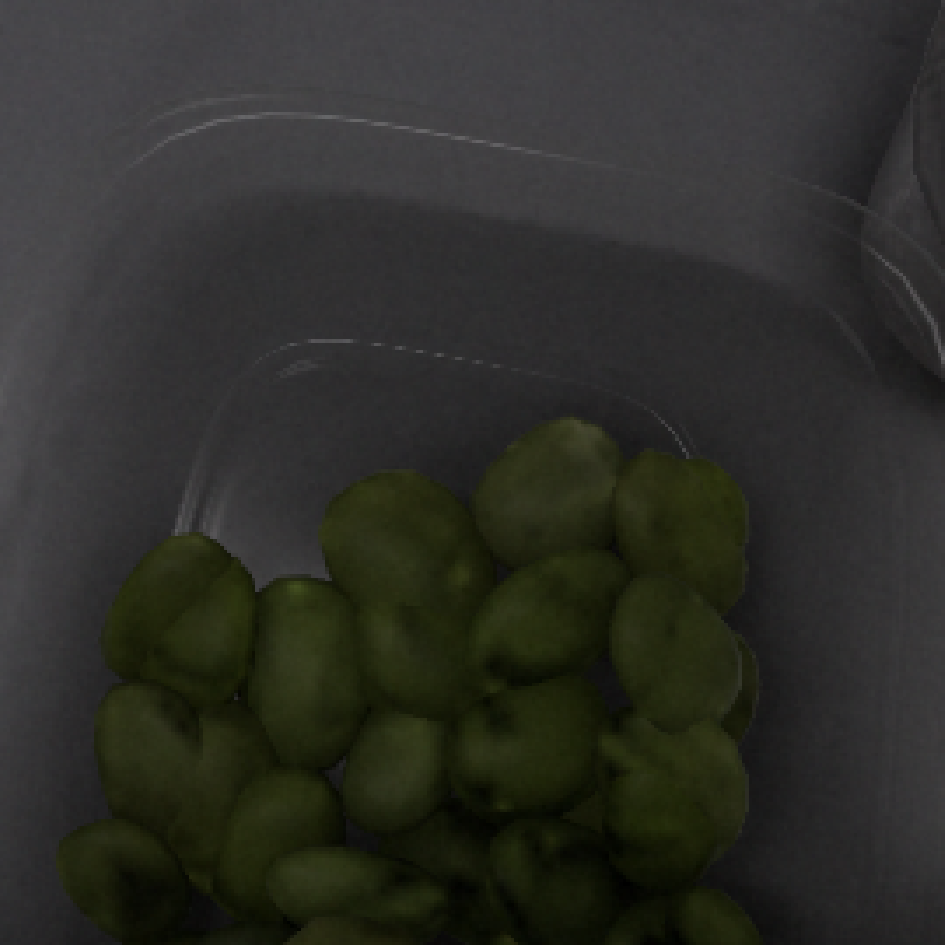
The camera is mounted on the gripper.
gripper opening for the bean near (299,635) (inches): 0.6
the bean near (299,635) depth estimate (inches): 5.8
the bean near (299,635) length (inches): 0.9
